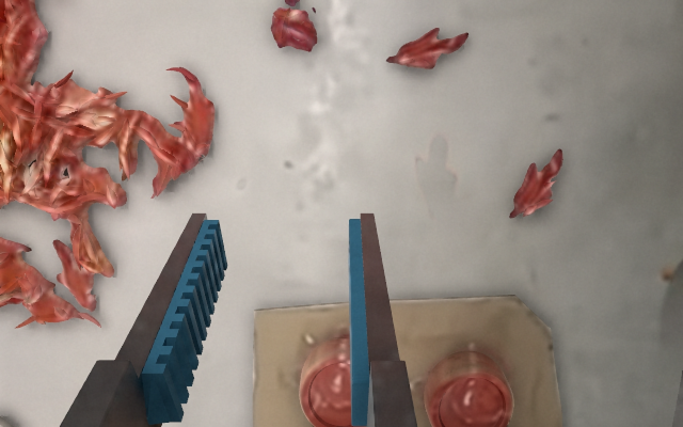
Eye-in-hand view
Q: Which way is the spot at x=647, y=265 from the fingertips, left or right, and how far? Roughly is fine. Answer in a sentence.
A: The sideways correction needed to align the end effector with the spot at x=647, y=265 is 16 centimeters right.
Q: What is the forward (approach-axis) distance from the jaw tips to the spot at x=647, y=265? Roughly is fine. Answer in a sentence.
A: The along-axis distance from the fingertips to the spot at x=647, y=265 works out to 7 centimeters.
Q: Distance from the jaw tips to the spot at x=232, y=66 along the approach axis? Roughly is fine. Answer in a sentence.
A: For the fingertips to be even with the spot at x=232, y=66, the arm must advance 12 centimeters.
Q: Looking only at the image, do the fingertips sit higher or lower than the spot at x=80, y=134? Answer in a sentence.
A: In the image, the fingertips appear lower than the spot at x=80, y=134.
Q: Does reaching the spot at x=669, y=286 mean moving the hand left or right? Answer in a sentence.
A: Relative to the end effector, the spot at x=669, y=286 falls on the right.
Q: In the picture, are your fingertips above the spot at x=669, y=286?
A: Yes.
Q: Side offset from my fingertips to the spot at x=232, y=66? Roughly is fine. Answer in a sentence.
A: Taken left-right from the claw, the spot at x=232, y=66 is located 4 centimeters left.
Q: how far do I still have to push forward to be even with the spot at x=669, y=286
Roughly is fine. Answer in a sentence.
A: Measured along the approach axis, the fingertips are short of the spot at x=669, y=286 by 6 centimeters.
